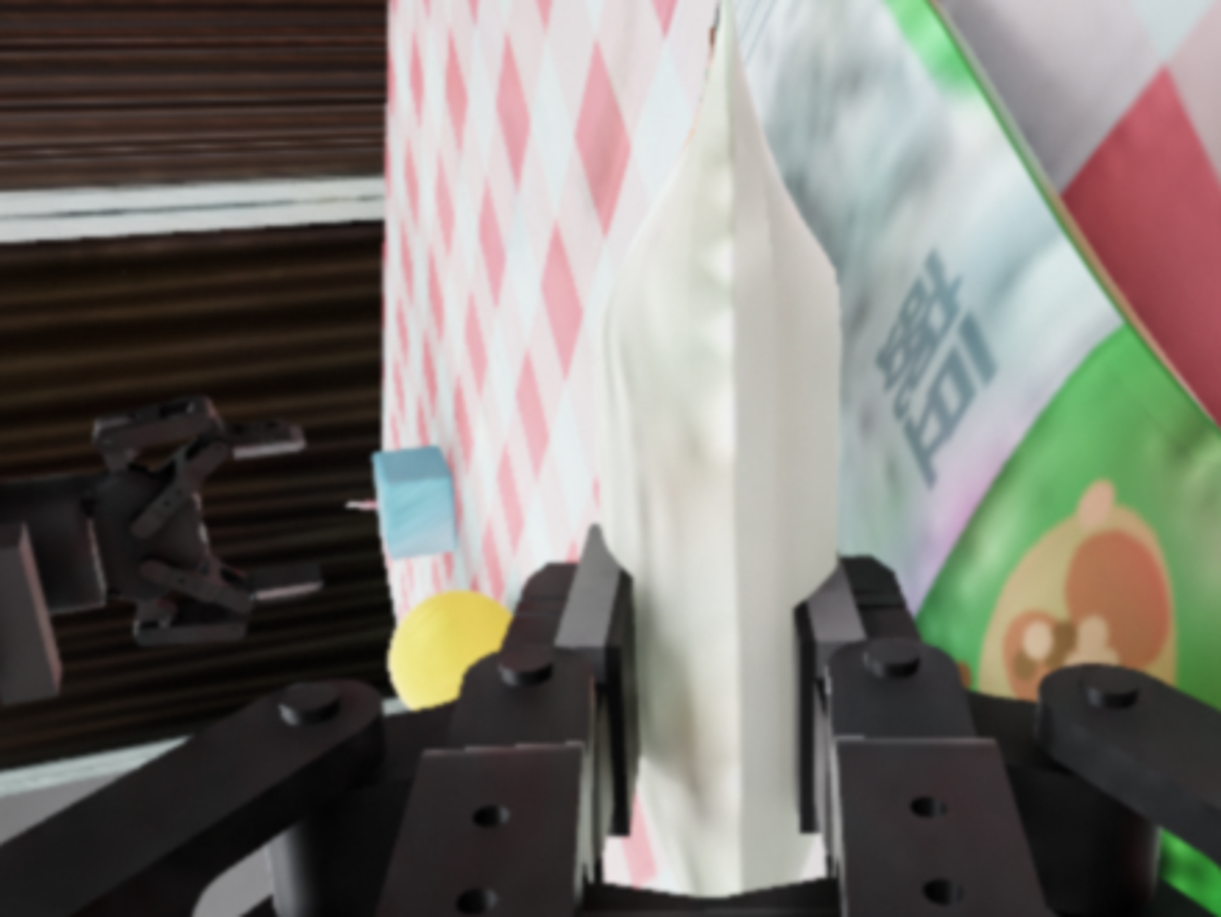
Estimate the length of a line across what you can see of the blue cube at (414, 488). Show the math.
Actual span: about 6.6 cm
Edges: (410, 448), (423, 557)
Span in pixels = sqrt((423 - 410)^2 + (557 - 448)^2) = 110 px
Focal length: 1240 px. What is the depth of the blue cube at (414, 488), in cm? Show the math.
Depth = focal length * actual span / span in pixels = 1240 * 6.6 / 110 = 74.4 cm
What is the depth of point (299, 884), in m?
0.11
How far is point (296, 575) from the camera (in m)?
0.74
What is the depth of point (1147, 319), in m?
0.15
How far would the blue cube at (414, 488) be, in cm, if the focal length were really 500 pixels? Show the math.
Depth = focal length * actual span / span in pixels = 500 * 6.6 / 110 = 30.0 cm
